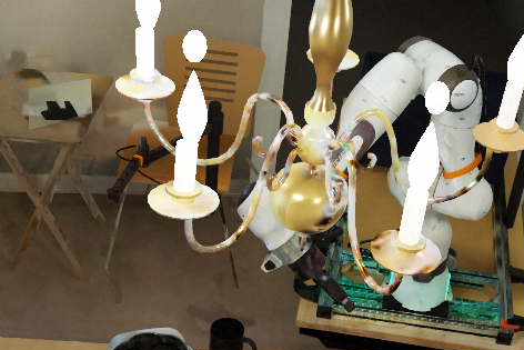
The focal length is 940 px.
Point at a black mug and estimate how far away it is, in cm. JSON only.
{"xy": [224, 340], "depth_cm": 223.5}
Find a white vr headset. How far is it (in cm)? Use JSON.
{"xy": [165, 345], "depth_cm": 223.5}
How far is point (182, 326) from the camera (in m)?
3.538
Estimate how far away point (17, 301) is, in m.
3.527
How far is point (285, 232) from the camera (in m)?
2.007
